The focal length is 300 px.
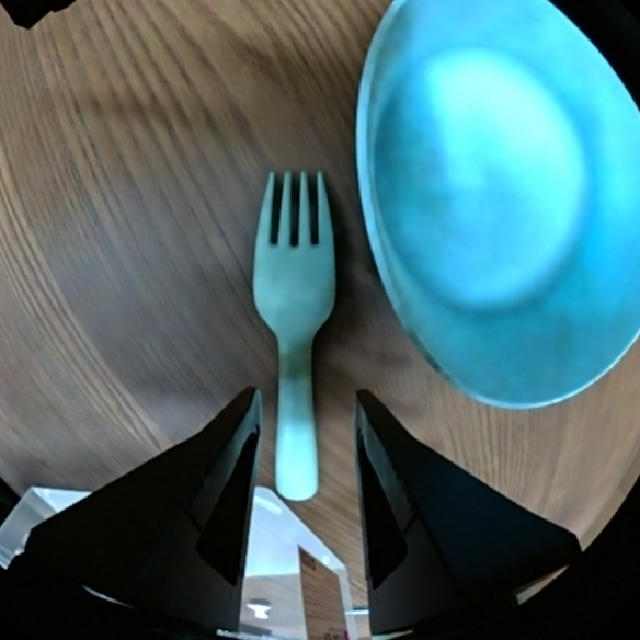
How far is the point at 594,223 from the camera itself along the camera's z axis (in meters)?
0.081

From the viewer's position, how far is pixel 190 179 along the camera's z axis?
0.084 m

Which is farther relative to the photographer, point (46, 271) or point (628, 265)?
point (46, 271)

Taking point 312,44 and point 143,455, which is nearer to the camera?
point 312,44

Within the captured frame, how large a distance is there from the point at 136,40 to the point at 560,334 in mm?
186

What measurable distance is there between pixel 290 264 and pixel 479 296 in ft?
0.227

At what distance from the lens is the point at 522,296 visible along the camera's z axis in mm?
99

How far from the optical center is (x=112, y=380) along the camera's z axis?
115 millimetres

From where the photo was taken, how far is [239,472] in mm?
79

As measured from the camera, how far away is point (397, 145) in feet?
0.257

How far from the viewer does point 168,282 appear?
3.84 inches

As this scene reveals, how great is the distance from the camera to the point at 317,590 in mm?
122

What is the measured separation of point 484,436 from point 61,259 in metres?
0.223

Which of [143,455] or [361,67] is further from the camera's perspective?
[143,455]

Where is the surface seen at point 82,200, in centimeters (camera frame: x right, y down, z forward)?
(-9.0, -4.5, 8.2)

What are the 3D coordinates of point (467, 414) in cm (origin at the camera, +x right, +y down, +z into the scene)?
(7.2, 4.7, 13.0)

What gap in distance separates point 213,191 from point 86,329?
0.279ft

